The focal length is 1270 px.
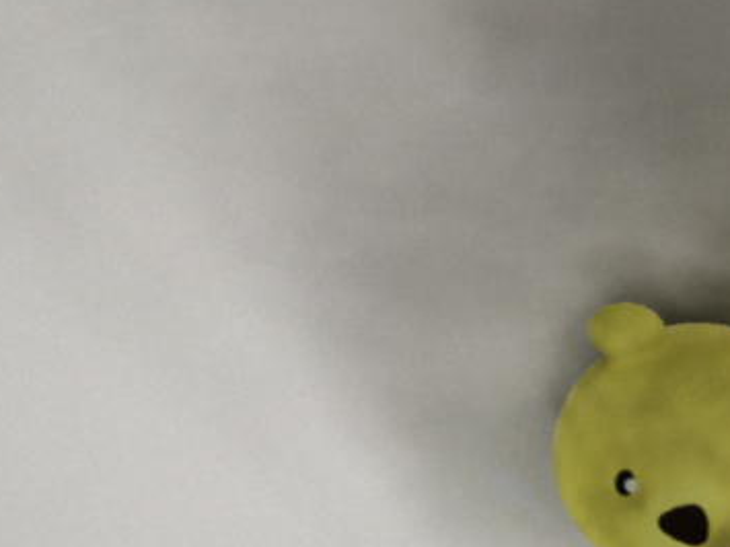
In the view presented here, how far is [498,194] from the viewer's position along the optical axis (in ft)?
0.70

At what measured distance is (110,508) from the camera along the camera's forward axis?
0.25m

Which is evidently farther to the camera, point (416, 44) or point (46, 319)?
point (46, 319)

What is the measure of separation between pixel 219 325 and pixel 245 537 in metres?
0.04

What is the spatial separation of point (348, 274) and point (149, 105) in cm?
4.3

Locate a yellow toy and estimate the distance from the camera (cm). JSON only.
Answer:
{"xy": [712, 486], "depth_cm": 18.8}

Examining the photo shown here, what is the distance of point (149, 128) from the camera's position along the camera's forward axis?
0.21 m

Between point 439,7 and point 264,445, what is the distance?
88 mm

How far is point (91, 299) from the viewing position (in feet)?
0.75

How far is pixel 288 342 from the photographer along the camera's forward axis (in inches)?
8.97

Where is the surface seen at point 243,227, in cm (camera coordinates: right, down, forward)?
(-2.0, -0.8, 21.9)

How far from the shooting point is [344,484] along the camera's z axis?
0.785 ft

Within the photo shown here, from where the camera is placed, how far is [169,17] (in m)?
0.21

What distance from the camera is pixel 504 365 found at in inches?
8.88

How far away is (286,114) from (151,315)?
0.148 ft

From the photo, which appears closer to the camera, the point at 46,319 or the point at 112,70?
the point at 112,70

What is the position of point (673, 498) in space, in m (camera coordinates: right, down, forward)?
(0.047, 0.034, 0.190)
